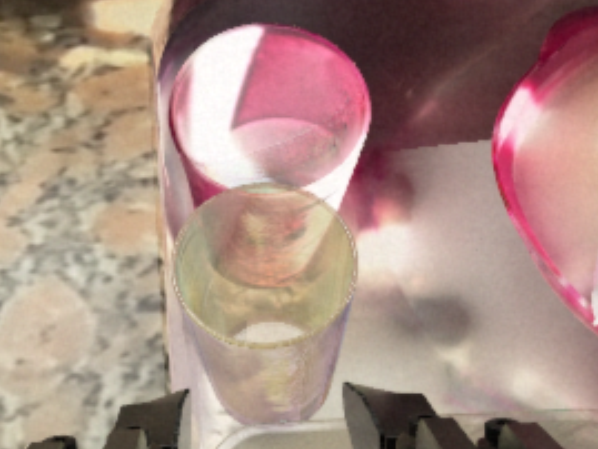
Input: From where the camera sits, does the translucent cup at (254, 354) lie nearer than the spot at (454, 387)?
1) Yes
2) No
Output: 1
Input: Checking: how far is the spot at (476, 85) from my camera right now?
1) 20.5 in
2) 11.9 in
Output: 1
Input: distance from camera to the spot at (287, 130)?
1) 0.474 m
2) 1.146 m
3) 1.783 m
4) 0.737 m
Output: 1
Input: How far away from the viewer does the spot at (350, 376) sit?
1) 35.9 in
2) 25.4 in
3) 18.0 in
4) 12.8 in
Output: 3
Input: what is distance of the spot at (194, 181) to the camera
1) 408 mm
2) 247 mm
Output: 1
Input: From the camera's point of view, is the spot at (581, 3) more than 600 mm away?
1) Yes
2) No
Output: 2
